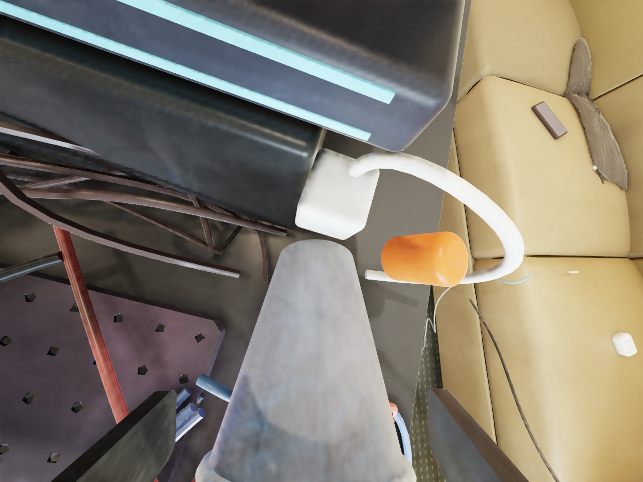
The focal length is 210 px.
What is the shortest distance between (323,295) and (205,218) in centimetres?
10.9

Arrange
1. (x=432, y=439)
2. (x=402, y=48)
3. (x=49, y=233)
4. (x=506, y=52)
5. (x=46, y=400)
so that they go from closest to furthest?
(x=402, y=48) → (x=432, y=439) → (x=46, y=400) → (x=49, y=233) → (x=506, y=52)

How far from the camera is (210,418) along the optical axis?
142 mm

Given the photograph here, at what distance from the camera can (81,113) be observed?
7.8 centimetres

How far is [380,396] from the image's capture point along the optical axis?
0.09 meters

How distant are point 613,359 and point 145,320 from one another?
970 millimetres

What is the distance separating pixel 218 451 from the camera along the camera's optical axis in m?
0.08

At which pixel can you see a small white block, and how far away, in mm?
(626, 340), 525 mm

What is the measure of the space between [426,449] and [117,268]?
1229mm

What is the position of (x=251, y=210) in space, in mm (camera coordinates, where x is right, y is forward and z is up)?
(-49, 145, 21)

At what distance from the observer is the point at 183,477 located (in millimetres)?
134

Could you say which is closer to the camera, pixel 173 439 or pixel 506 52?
pixel 173 439

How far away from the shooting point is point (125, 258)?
0.490 feet

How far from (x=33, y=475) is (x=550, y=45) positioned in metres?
1.40

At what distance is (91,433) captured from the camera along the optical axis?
0.12 m

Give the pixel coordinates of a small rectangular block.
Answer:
[540,112]

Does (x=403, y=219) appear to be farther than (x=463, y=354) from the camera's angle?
No

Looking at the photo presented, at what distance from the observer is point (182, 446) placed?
131 mm

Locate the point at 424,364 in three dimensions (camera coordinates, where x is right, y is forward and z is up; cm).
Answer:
(45.1, 90.7, -54.1)
